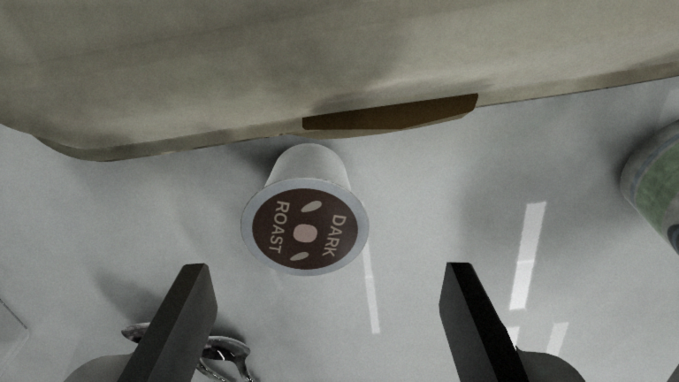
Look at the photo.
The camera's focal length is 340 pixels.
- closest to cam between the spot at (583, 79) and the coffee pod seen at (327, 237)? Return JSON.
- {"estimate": "spot at (583, 79)"}
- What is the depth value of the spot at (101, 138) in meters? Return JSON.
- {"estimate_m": 0.097}
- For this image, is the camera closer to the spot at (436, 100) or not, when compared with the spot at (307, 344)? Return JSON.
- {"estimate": true}
